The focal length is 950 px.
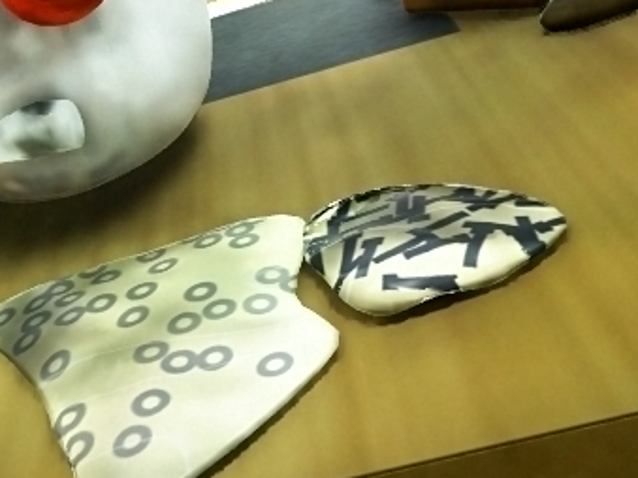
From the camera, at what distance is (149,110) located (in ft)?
1.244

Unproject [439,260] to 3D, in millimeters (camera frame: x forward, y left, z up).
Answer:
(282, -36, -6)

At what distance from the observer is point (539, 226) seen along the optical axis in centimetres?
29.2

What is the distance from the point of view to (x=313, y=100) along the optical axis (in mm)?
447

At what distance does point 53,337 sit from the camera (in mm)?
307

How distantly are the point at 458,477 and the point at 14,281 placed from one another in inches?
8.21

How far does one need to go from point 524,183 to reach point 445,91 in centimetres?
10.1

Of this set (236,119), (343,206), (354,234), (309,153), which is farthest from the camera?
(236,119)

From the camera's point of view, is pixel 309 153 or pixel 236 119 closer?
pixel 309 153

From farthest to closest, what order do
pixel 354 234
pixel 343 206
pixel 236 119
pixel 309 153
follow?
pixel 236 119, pixel 309 153, pixel 343 206, pixel 354 234

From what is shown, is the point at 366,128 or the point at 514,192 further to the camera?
the point at 366,128

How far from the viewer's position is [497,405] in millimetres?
235

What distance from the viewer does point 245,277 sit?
311 mm

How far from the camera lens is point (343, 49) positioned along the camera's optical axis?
0.499 metres

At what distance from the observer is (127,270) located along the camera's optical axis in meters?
0.338

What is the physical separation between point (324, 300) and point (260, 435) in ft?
0.196

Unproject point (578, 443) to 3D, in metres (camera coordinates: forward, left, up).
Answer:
(0.225, -0.062, -0.048)

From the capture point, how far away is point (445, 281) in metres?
0.277

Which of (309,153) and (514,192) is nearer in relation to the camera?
(514,192)

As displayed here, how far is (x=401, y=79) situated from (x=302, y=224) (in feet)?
0.425

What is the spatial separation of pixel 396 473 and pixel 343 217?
0.123 m

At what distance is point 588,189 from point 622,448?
0.360ft

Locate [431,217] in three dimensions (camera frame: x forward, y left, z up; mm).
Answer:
(307, -37, 7)
